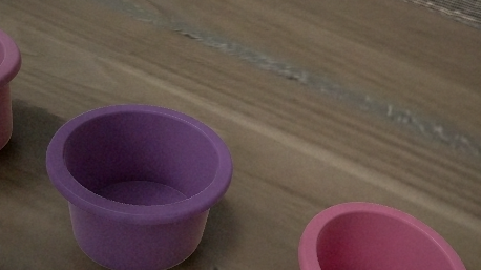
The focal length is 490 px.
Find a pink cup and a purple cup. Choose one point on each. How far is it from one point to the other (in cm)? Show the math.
Pink cup: pixel (379, 269), depth ≈ 21.2 cm
Purple cup: pixel (165, 158), depth ≈ 22.3 cm
Gap across the image ≈ 10.6 cm
Depth gap = 22.3 − 21.2 = 1.1 cm
Straight-line distance = √(gap across the image² + depth gap²) = √(10.6² + 1.1²) = 10.7 cm
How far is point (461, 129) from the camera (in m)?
0.351
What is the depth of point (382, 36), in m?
0.448
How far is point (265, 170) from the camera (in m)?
0.267
